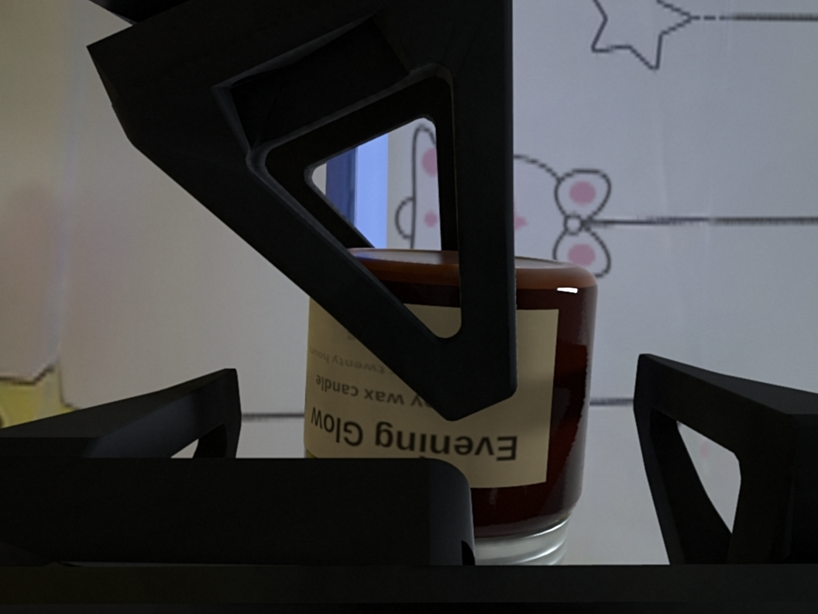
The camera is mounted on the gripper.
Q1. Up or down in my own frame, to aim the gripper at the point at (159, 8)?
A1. The gripper should go up.

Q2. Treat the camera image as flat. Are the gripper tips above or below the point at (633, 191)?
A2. The gripper tips appear below the point at (633, 191) in the camera image.

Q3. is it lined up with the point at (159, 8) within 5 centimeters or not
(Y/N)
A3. N

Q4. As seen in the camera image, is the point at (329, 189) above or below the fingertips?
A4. The point at (329, 189) appears above the fingertips in the camera image.

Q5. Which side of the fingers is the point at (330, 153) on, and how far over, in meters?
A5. It comes to 0.027 meters to the left.

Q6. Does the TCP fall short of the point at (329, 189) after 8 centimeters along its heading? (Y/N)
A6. Y

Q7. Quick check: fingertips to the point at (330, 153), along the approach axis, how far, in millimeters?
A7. Roughly 47 millimeters.

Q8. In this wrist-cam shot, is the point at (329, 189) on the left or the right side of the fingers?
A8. Looks like left.

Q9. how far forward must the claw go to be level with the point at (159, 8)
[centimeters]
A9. 1.2 centimeters or so.

